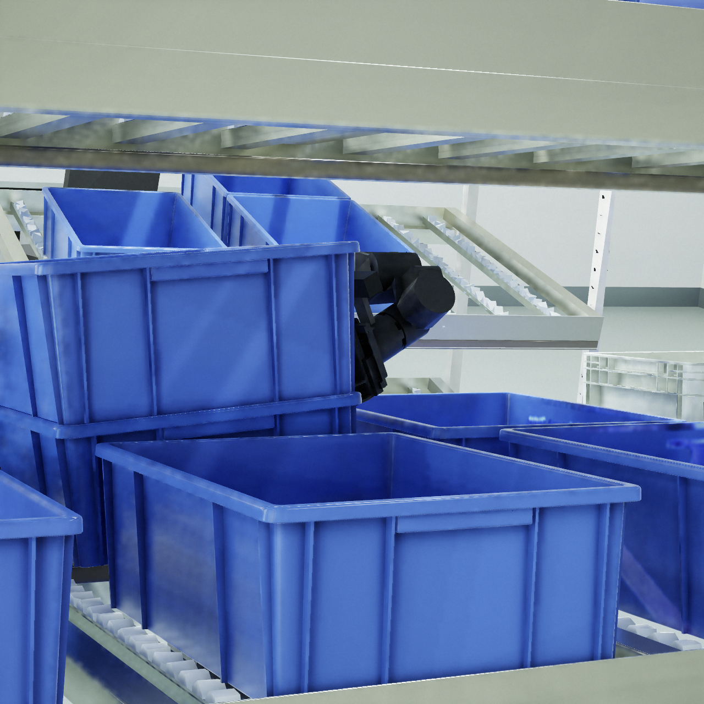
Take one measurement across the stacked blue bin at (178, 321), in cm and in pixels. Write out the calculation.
Physical size: about 18.0 cm
Opposite edges: (174, 250), (185, 411)
Apparent size = sqrt((185 - 174)^2 + (411 - 250)^2) = 161 px
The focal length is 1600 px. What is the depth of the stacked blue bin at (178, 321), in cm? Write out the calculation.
Depth = focal length * physical size / apparent size = 1600 * 18.0 / 161 = 178.9 cm
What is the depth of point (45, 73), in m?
1.091
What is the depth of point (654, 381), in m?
2.427
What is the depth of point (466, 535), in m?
1.368
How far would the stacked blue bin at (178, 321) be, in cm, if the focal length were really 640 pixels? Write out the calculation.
Depth = focal length * physical size / apparent size = 640 * 18.0 / 161 = 71.6 cm
